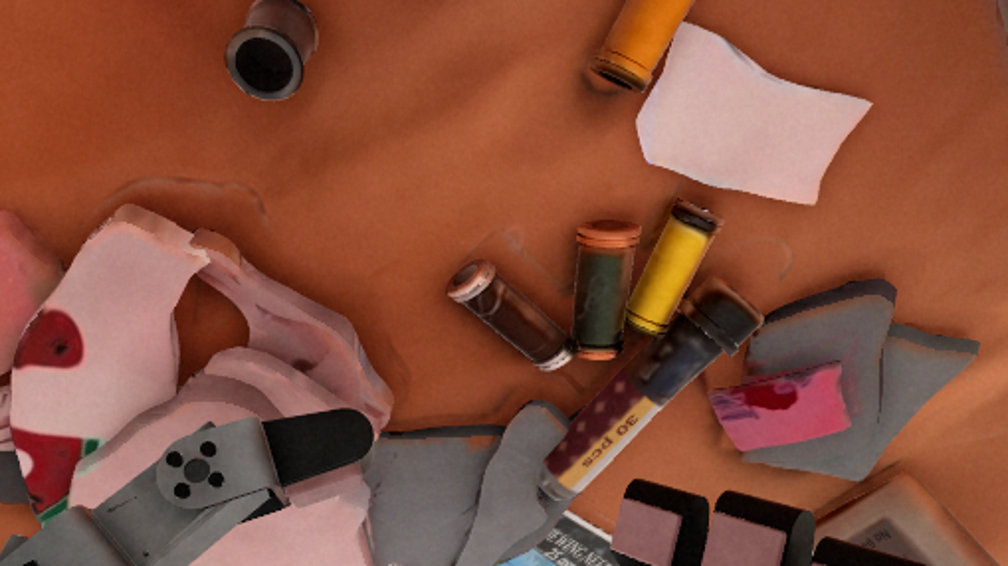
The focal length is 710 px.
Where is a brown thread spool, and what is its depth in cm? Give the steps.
Location: (484, 293)
Edge pixels: (459, 270), (565, 363)
Span in the image = sqrt((565 - 459)^2 + (363 - 270)^2) = 141 px
Real span: about 6.0 cm
Depth = focal length * real span / span in the image = 710 * 6.0 / 141 = 30.2 cm
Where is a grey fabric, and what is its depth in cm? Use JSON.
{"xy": [832, 412], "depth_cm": 32.4}
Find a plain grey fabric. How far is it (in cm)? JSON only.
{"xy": [923, 365], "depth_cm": 33.6}
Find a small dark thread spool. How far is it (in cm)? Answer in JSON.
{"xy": [256, 56], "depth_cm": 20.4}
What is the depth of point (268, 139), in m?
0.245
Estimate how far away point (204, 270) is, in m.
0.257
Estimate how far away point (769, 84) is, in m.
0.256
